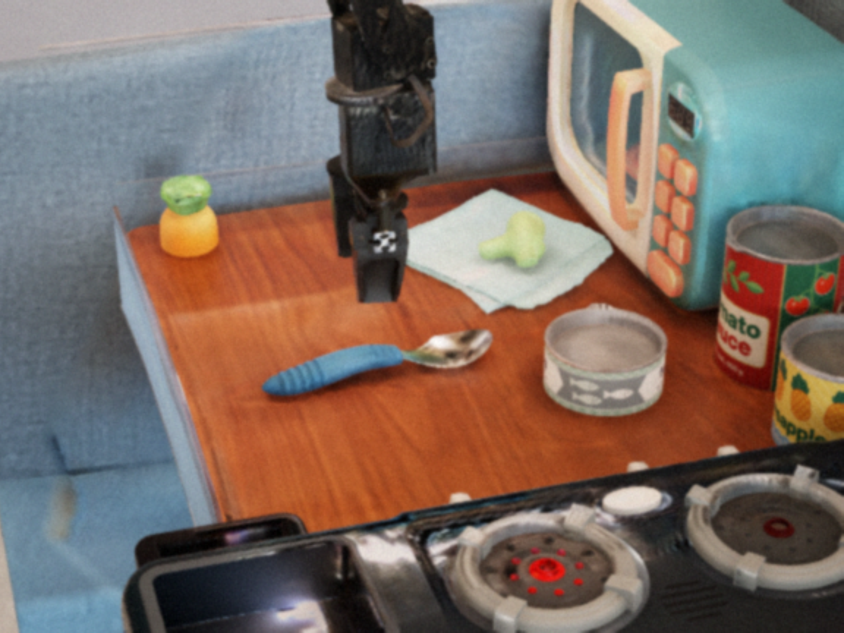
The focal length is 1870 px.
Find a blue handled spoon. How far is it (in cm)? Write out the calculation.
Position in the image: (318, 372)
Edges: (266, 380), (492, 342)
Size in the image = sqrt((492 - 266)**2 + (380 - 342)**2) = 229 px
True size ~ 13.1 cm
Distance = focal length * true size / size in the image = 1870 * 13.1 / 229 = 107.0 cm
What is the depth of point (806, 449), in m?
0.908
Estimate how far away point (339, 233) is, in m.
1.021
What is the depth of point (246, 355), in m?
1.080
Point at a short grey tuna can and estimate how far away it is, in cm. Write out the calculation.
Position in the image: (619, 352)
Edges: (543, 359), (664, 359)
Size in the image = 664 - 543 = 121 px
True size ~ 6.5 cm
Distance = focal length * true size / size in the image = 1870 * 6.5 / 121 = 100.5 cm
